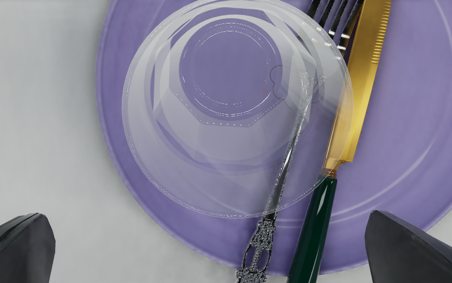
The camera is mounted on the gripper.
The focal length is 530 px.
Operator: right shift needed to reach the silver fork seen at (244, 275)?
Robot: yes
Operator: Still short of the clear glass seen at (212, 66) after the jaws advance 10 inches straight ahead?
Robot: no
Operator: Which way should the end effector shift to line up with the spot at (308, 0), left or right?
Robot: right
Operator: Along the approach direction, how far is the silver fork seen at (244, 275) past the fingertips?
Robot: 2.0 inches
